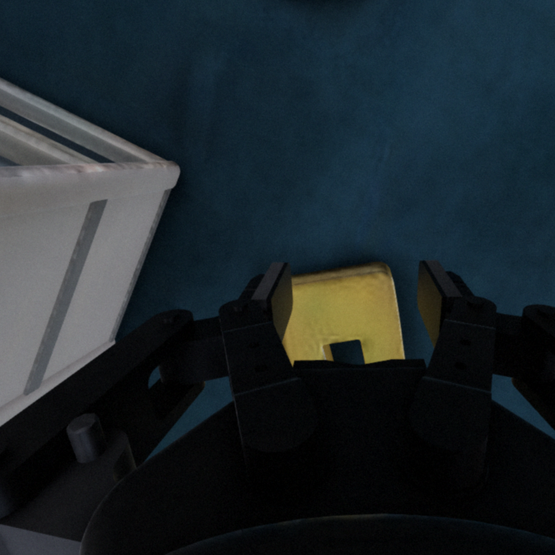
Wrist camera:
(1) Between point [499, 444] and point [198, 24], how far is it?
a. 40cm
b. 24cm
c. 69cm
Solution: b. 24cm
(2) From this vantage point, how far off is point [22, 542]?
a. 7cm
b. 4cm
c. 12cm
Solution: a. 7cm
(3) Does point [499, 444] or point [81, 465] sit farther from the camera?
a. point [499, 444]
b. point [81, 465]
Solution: b. point [81, 465]
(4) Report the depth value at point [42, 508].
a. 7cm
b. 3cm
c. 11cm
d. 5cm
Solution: a. 7cm
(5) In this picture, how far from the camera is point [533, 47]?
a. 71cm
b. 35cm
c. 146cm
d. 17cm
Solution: d. 17cm
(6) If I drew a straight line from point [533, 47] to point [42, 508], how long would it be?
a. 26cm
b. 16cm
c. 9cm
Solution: a. 26cm
